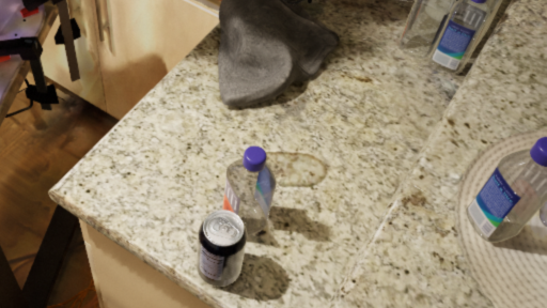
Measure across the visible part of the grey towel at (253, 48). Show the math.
Physical size ≈ 18.3 cm
Edges: (219, 23), (297, 81)
Apparent size = √((297 - 219)² + (81 - 23)²) = 97 px
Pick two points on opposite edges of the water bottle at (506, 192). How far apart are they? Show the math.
Physical size ≈ 7.5 cm
Edges: (488, 177), (532, 216)
Apparent size = √((532 - 488)² + (216 - 177)²) = 59 px
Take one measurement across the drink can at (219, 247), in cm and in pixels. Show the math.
Physical size ≈ 6.3 cm
Edges: (197, 246), (244, 249)
Apparent size = √((244 - 197)² + (249 - 246)²) = 47 px
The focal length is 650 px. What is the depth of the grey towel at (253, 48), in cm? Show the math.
Distance from the camera = focal length · physical size / apparent size = 650 · 18.3 / 97 = 122.6 cm
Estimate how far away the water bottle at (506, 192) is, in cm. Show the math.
Distance from the camera = focal length · physical size / apparent size = 650 · 7.5 / 59 = 82.6 cm
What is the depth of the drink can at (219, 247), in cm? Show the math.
Distance from the camera = focal length · physical size / apparent size = 650 · 6.3 / 47 = 87.1 cm
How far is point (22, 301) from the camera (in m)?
1.63
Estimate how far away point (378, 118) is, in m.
1.14
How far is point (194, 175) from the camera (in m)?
1.05
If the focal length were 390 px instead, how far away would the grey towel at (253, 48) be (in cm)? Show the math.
Distance from the camera = focal length · physical size / apparent size = 390 · 18.3 / 97 = 73.6 cm
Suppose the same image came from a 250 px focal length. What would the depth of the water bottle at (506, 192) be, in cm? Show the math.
Distance from the camera = focal length · physical size / apparent size = 250 · 7.5 / 59 = 31.8 cm
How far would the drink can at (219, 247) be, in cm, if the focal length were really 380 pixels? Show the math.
Distance from the camera = focal length · physical size / apparent size = 380 · 6.3 / 47 = 50.9 cm
